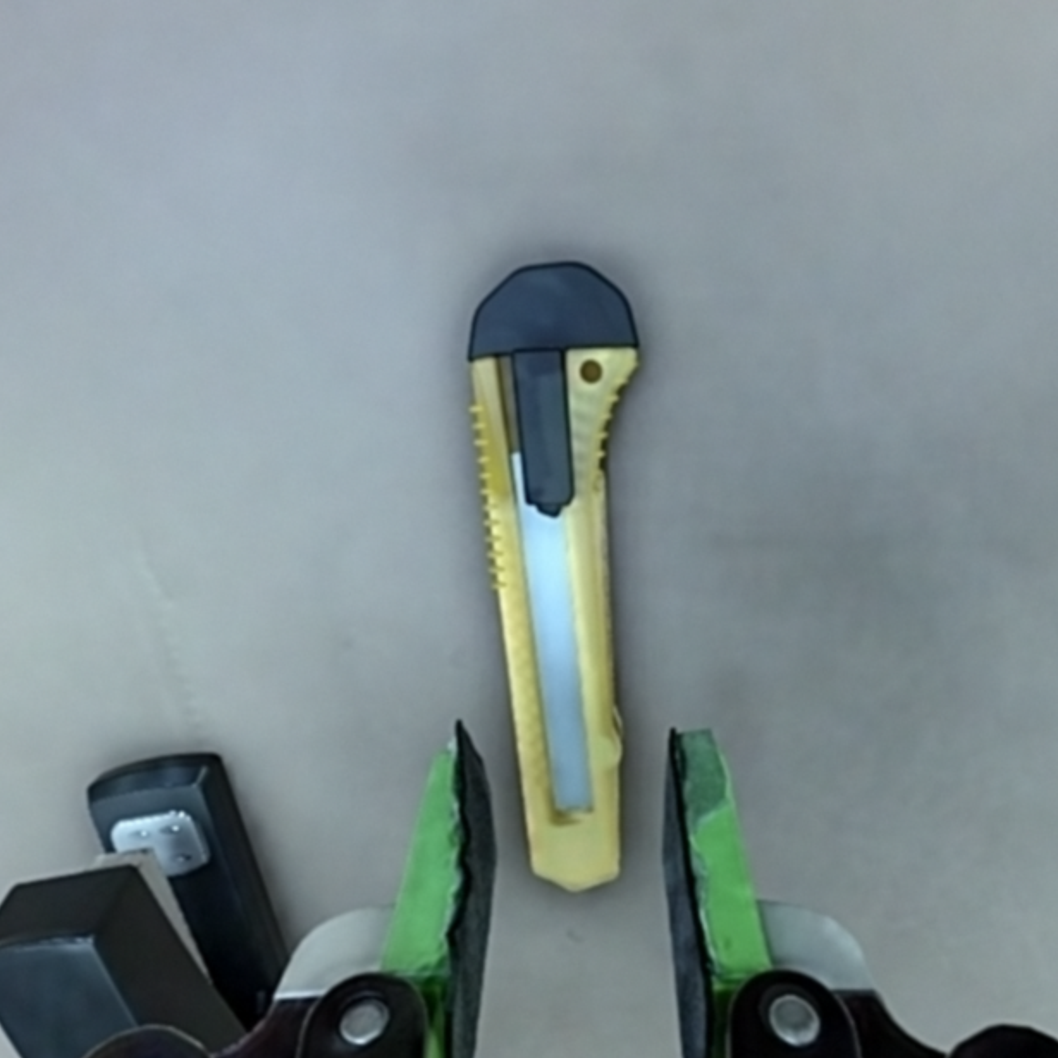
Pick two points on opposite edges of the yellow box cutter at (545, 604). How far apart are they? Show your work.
Physical size ~ 12.5 cm
Endpoints: (535, 873), (555, 347)
Apparent size = sqrt((555 - 535)**2 + (873 - 347)**2) = 526 px
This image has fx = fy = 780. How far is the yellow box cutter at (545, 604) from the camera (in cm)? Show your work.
Depth = focal length * physical size / apparent size = 780 * 12.5 / 526 = 18.5 cm
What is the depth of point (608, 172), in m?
0.165
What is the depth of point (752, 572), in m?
0.186
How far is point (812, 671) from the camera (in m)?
0.192
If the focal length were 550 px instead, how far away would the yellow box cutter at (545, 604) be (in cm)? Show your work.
Depth = focal length * physical size / apparent size = 550 * 12.5 / 526 = 13.1 cm
